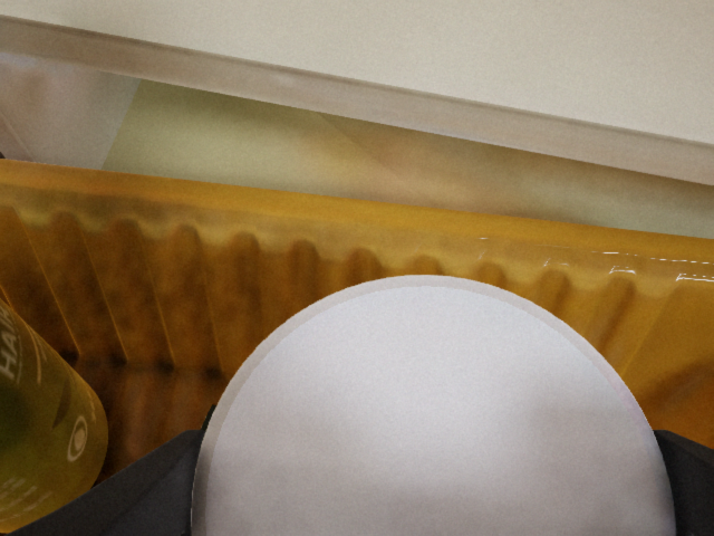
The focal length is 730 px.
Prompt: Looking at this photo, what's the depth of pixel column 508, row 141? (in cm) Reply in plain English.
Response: It's roughly 15.6 centimetres from the lens.

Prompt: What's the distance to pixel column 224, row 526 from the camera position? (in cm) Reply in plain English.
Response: Looks like 9.2 centimetres.

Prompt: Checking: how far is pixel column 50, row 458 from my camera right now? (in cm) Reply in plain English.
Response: Depth: 17.1 centimetres.

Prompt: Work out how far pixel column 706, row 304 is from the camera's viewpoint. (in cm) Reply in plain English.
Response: Maybe 17.1 centimetres.

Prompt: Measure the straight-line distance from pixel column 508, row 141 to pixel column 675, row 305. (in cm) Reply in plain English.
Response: My estimate is 5.8 centimetres.

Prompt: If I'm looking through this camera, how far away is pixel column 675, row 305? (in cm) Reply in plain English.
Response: Maybe 17.2 centimetres.

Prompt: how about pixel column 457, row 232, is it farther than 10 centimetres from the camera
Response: Yes

